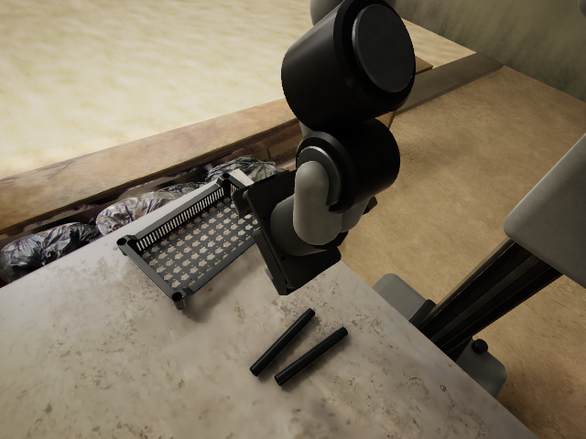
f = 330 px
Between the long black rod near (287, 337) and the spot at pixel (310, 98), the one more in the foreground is the spot at pixel (310, 98).
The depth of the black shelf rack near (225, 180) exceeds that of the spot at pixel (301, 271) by 15.2 inches.
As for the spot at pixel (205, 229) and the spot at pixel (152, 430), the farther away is the spot at pixel (205, 229).
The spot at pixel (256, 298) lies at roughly 23.0 inches from the camera.
